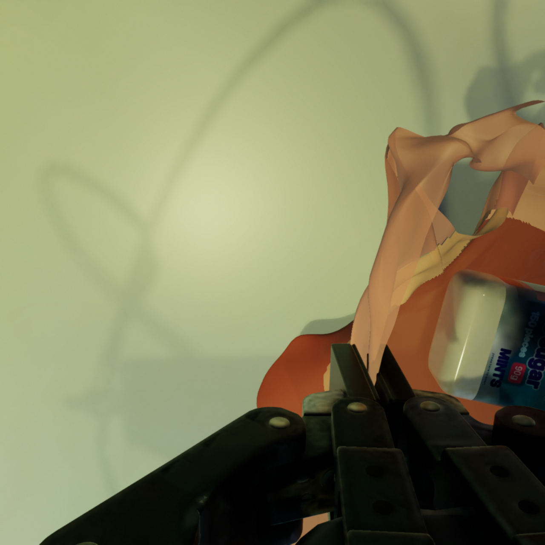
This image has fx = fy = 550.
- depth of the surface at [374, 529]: 0.079 meters
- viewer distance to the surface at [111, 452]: 0.346 meters
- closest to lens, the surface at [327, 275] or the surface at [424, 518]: the surface at [424, 518]
